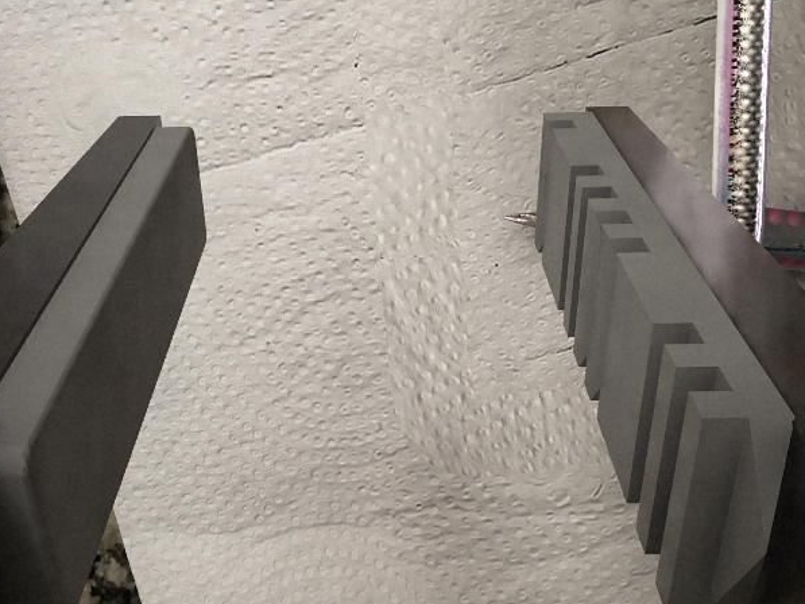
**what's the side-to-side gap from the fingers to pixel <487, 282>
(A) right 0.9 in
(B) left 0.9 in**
(A)

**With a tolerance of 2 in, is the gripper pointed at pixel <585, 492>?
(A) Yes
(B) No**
(B)

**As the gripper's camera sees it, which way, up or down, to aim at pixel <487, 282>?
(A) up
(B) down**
(B)

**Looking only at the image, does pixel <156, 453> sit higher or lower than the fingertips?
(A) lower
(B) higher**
(A)

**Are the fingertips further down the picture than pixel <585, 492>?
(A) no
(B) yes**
(A)

